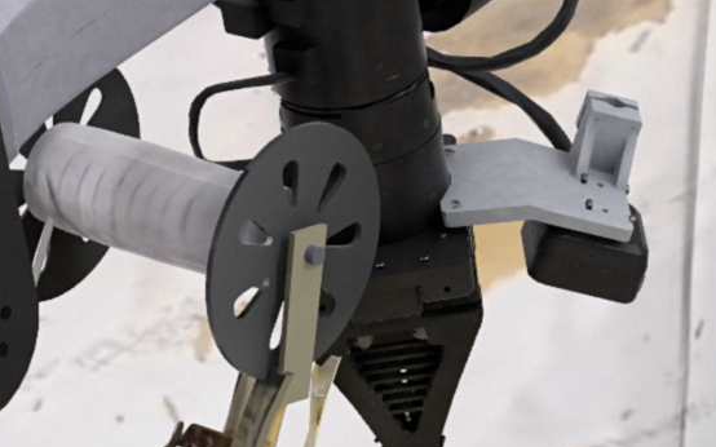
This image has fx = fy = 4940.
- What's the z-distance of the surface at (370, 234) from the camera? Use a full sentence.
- The surface at (370, 234) has a depth from the camera of 1.71 m.
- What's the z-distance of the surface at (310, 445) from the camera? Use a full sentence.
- The surface at (310, 445) has a depth from the camera of 1.80 m.
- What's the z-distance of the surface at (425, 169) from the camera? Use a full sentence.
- The surface at (425, 169) has a depth from the camera of 1.78 m.
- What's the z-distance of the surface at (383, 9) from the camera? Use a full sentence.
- The surface at (383, 9) has a depth from the camera of 1.74 m.
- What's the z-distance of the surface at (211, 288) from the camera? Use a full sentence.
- The surface at (211, 288) has a depth from the camera of 1.64 m.
